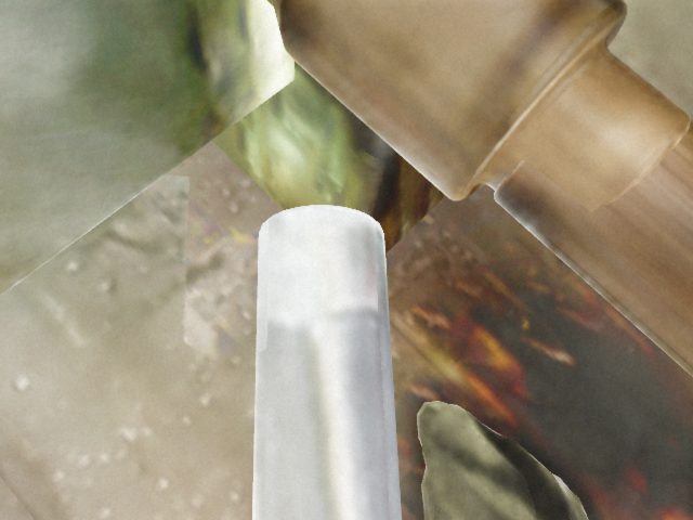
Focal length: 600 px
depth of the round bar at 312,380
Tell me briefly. Approximately 3.5 inches.
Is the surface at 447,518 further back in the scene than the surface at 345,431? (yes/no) yes
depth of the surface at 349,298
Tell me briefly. It's 3.7 inches away.
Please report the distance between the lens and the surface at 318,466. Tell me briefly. Close to 3.3 inches.
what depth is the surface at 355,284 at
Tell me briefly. I'd estimate 3.7 inches.
